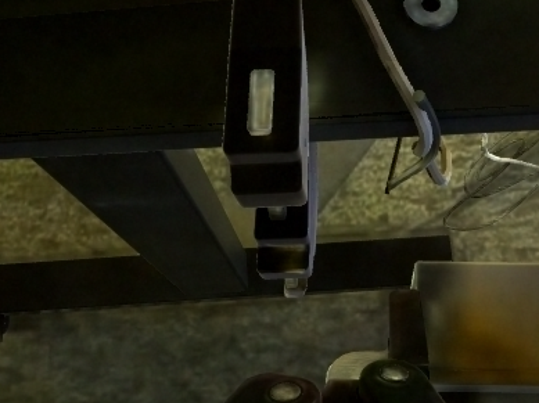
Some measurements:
Question: If I'm looking through this camera, how far away is the washer (cm)?
Answer: 25.4

Question: How far off are the gripper fingertips from the cord at pixel [383, 51] (cm)?
Answer: 10.0

Question: If you want to line up with the washer, is it a left or a right move?
Answer: left

